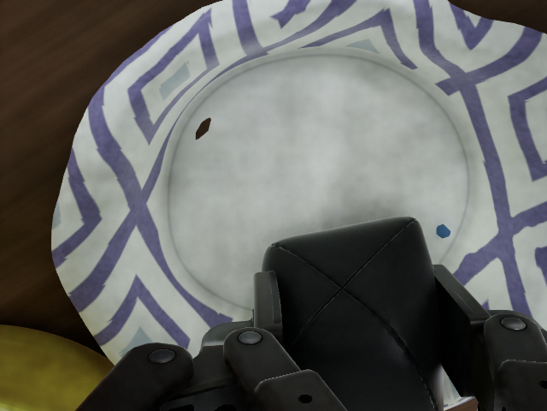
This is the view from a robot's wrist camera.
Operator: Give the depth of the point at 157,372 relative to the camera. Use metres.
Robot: 0.107 m
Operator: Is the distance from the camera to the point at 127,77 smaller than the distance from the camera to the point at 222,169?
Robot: Yes
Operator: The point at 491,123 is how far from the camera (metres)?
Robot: 0.159 m
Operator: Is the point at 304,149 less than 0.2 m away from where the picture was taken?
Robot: Yes
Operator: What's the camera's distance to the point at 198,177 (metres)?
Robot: 0.176 m
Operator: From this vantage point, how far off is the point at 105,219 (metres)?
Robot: 0.148 m
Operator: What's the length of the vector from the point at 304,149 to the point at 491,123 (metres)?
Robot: 0.055 m
